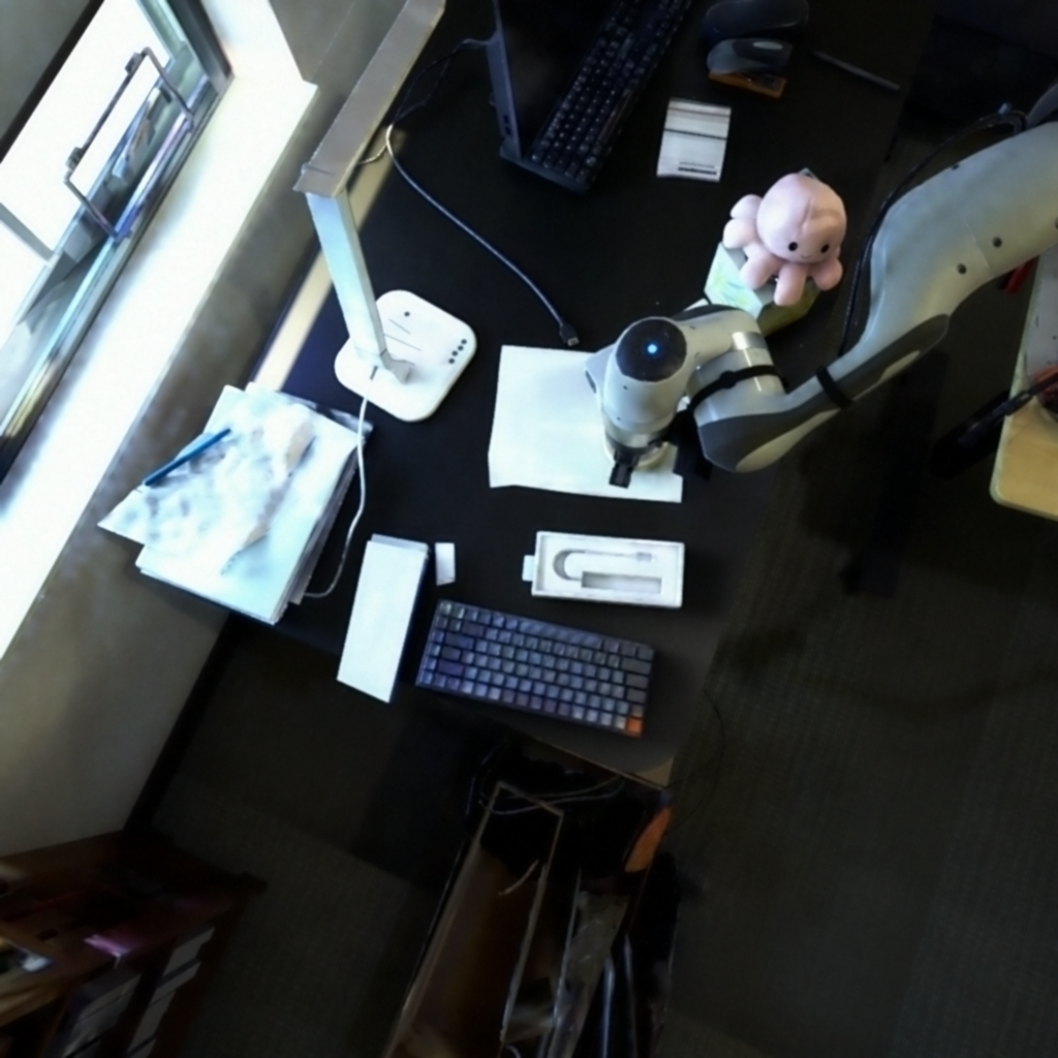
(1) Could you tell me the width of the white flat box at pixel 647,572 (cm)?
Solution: 9.2cm
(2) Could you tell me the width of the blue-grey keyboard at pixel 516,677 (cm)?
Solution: 12.4cm
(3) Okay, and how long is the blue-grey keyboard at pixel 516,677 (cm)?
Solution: 30.7cm
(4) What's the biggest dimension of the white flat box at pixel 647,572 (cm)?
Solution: 22.4cm
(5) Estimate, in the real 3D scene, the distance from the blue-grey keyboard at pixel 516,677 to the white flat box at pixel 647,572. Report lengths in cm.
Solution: 23.3cm
